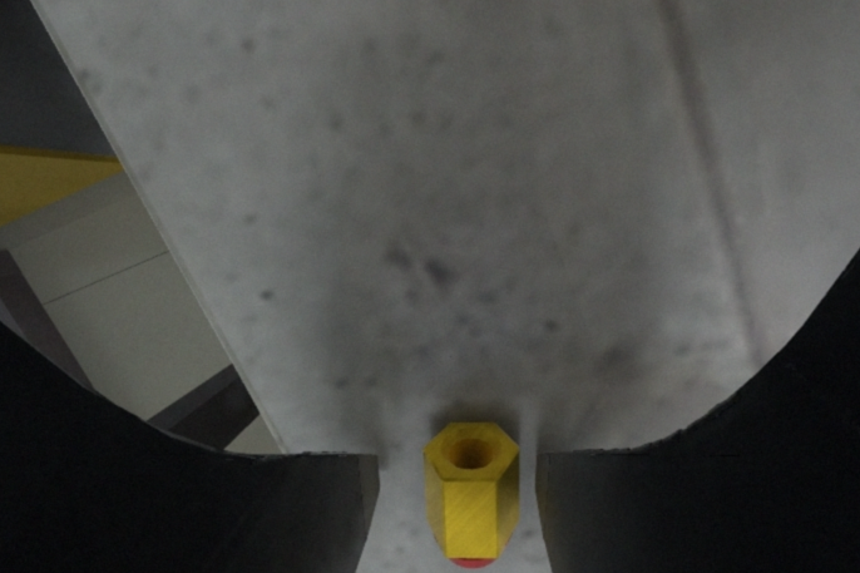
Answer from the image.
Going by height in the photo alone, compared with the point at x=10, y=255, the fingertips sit lower.
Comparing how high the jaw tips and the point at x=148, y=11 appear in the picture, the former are lower.
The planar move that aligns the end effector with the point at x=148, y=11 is 2.8 inches to the left and 4.3 inches up.
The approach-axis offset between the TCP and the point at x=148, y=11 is 0.5 inches.
